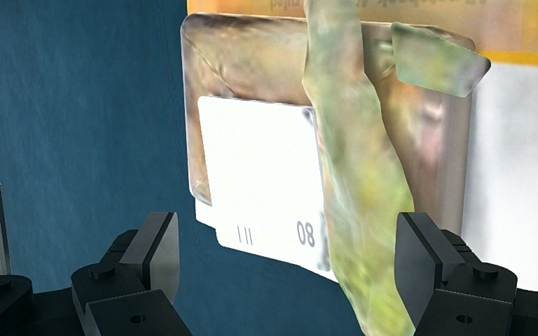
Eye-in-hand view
lateral correction for pixel (225,68)	Left
lateral correction for pixel (393,47)	Right
lateral correction for pixel (374,312)	Right
pixel (393,47) along-axis offset from the gripper tips	37 mm
